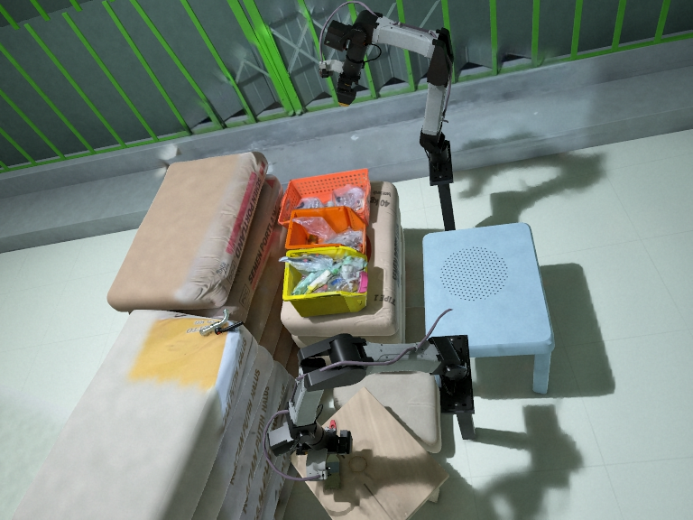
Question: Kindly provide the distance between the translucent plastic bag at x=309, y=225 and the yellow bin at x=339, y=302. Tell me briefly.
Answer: About 0.30 metres, straight-line.

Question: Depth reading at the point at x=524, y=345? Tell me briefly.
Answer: 1.34 metres, roughly.

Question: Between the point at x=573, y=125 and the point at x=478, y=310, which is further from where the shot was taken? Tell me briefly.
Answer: The point at x=573, y=125 sits farther back.

